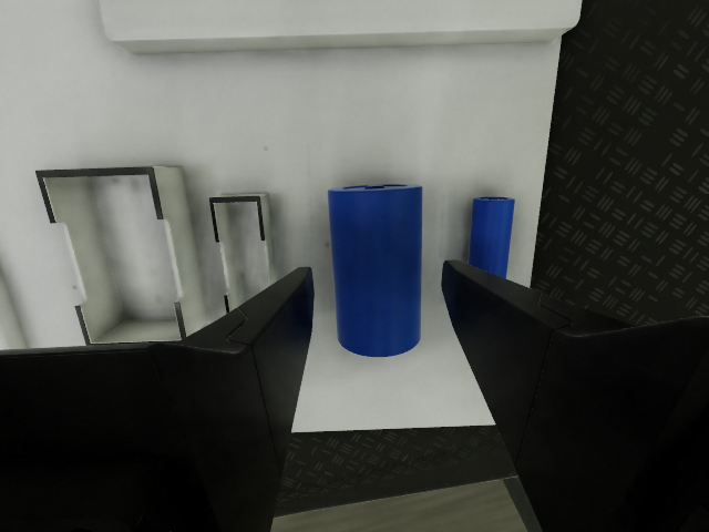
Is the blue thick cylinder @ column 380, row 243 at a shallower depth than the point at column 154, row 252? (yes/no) Yes.
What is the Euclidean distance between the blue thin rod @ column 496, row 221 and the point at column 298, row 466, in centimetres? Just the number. 16.0
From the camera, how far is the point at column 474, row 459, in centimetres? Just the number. 18.5
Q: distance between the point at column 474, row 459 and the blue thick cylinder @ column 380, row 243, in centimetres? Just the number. 15.2
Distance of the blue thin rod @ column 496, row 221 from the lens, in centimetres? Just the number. 12.2
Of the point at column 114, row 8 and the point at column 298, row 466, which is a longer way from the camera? point at column 298, row 466
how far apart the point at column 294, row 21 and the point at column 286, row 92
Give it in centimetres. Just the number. 2.3
